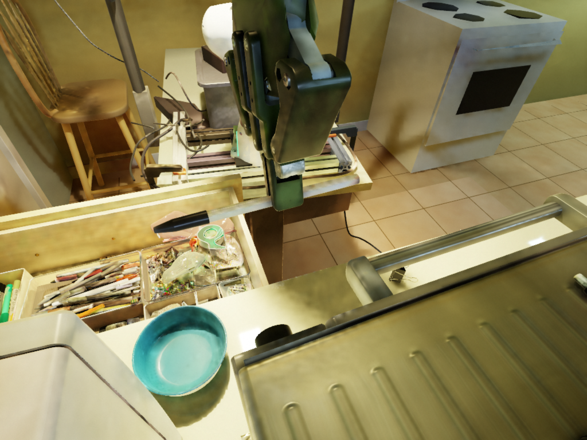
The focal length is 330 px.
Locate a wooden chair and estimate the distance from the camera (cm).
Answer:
(70,101), 154.3 cm

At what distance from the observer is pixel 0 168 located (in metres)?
1.37

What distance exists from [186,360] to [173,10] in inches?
75.11

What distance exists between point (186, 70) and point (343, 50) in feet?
2.49

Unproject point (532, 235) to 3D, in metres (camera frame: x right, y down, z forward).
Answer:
(0.468, 0.031, 0.646)

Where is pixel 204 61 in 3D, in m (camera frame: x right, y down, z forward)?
(-0.295, -0.528, 1.098)

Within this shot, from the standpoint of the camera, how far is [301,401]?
0.622ft

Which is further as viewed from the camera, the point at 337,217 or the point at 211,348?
the point at 337,217

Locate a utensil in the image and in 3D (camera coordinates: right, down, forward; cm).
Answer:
(198,219), at (-6.0, 0.0, 21.0)

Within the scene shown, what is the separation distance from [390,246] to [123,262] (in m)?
1.44

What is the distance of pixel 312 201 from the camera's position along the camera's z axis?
1.12 meters

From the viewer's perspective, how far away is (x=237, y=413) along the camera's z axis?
16.01 inches

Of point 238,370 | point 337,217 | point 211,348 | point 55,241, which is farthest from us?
point 337,217

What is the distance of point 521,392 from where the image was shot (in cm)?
19.7

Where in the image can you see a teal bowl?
(176,357)

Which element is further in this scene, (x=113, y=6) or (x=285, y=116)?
(x=113, y=6)

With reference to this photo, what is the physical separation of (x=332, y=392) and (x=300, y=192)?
12.4 centimetres

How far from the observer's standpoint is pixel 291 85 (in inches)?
5.33

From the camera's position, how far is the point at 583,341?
0.22m

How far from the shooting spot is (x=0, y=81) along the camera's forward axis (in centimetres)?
150.6
